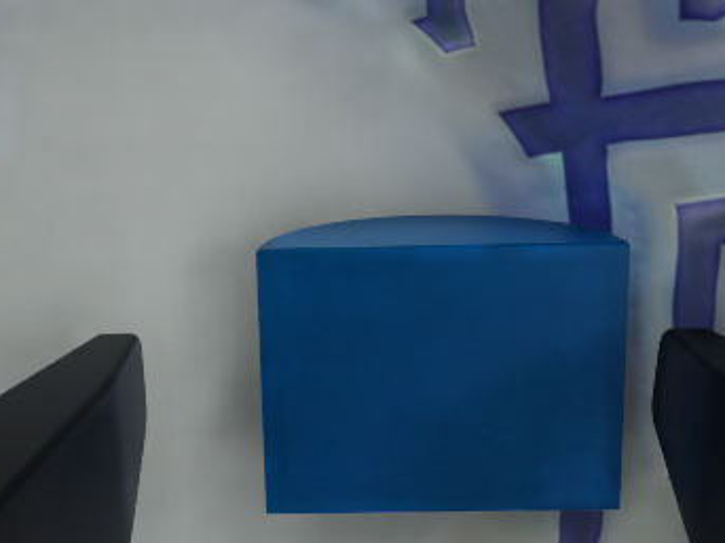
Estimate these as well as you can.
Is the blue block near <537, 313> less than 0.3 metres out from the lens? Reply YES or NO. YES.
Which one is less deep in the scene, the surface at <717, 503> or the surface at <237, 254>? surface at <717, 503>
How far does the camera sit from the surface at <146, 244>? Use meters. 0.122
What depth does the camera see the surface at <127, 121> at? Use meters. 0.119
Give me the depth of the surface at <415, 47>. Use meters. 0.118
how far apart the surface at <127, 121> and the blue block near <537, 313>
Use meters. 0.049
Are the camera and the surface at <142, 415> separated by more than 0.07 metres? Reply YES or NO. YES.
